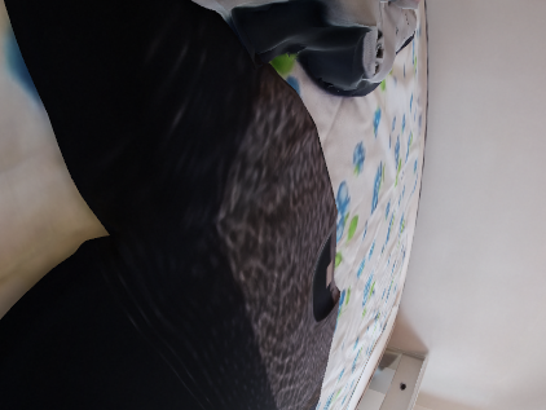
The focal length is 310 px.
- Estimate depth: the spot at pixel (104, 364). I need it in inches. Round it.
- That's 6 in.
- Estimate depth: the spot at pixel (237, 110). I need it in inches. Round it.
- That's 8 in.
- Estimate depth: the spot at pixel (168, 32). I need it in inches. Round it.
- That's 6 in.
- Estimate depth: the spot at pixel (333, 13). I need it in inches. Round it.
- That's 8 in.
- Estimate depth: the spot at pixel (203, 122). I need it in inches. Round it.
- That's 7 in.
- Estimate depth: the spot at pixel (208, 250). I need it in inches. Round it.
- That's 8 in.
